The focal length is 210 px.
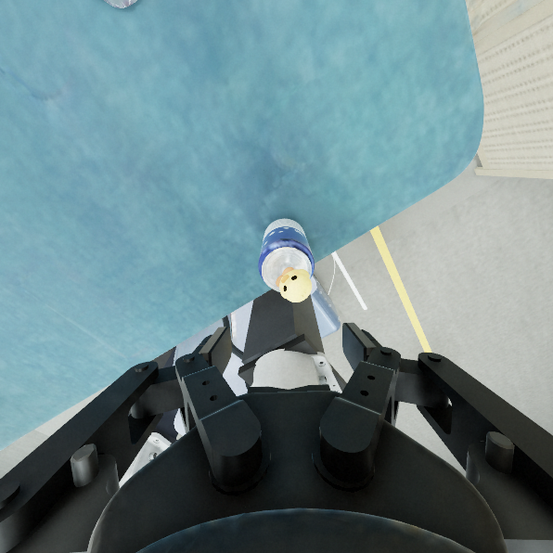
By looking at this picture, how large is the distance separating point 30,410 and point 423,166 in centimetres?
98.3

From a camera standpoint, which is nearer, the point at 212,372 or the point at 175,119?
the point at 212,372

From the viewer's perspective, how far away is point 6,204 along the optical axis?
0.315 metres

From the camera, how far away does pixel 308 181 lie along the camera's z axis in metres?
0.291

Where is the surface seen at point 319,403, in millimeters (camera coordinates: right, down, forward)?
(15, 42, 72)

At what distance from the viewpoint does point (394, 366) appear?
0.087 m

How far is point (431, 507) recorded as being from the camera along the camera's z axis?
0.043m

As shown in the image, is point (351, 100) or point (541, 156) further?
point (541, 156)

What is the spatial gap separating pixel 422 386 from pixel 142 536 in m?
0.099

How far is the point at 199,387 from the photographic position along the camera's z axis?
7.4cm

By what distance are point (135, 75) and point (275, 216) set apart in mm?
229

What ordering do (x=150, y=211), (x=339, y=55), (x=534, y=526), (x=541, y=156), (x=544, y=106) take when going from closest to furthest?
(x=534, y=526) → (x=339, y=55) → (x=150, y=211) → (x=544, y=106) → (x=541, y=156)

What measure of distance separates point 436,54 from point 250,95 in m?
0.219

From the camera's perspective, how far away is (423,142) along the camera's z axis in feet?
0.870

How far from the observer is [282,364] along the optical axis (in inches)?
16.04

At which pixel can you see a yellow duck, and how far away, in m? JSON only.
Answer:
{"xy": [290, 279], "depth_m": 0.209}

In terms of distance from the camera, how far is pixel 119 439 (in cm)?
7.4

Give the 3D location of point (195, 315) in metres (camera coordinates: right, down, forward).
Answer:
(-0.153, 0.073, 0.409)
